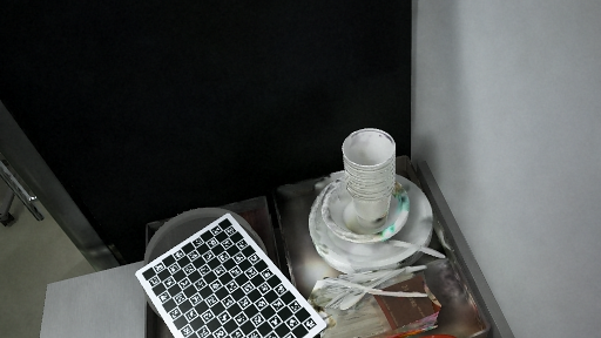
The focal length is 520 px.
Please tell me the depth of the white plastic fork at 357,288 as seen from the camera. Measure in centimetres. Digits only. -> 84.4
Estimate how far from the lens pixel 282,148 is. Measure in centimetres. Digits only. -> 101.0
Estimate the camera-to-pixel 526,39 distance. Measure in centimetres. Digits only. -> 53.3
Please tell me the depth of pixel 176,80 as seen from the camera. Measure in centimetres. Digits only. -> 85.0
